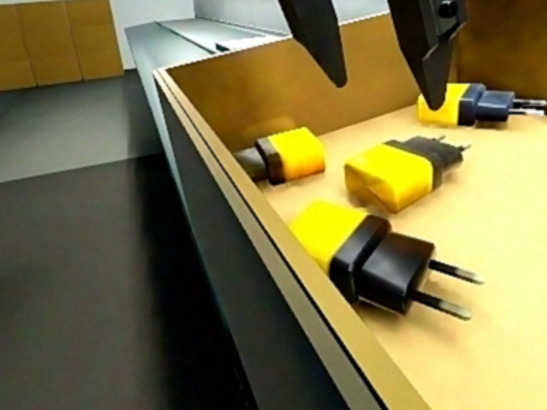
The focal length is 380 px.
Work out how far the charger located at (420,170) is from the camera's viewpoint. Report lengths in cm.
Approximately 19.6 centimetres.

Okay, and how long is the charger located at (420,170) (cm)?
Approximately 6.2 centimetres.

